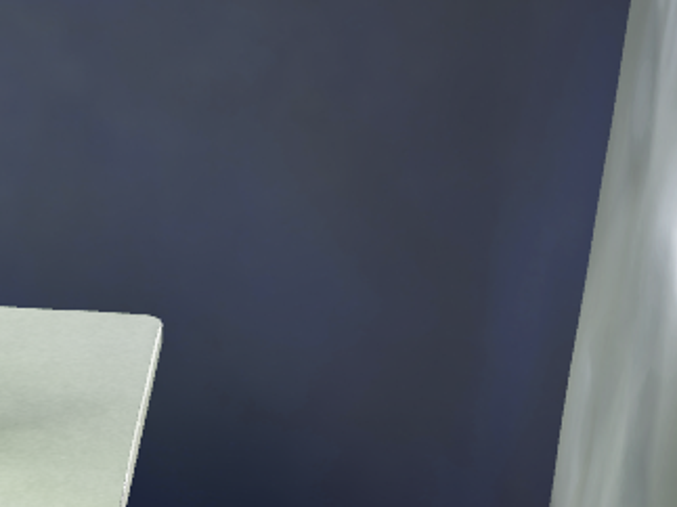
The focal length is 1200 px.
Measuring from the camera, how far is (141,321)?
4.593 ft

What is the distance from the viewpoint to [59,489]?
41.44 inches

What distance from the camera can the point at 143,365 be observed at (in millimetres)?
1293

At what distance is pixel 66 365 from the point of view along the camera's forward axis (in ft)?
4.194

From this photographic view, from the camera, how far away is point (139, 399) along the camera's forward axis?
4.006 feet

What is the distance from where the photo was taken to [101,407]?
119.8 cm

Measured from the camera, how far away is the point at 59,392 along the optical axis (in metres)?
1.220

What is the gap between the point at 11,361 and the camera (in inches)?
50.28

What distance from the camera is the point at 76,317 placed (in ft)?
4.581
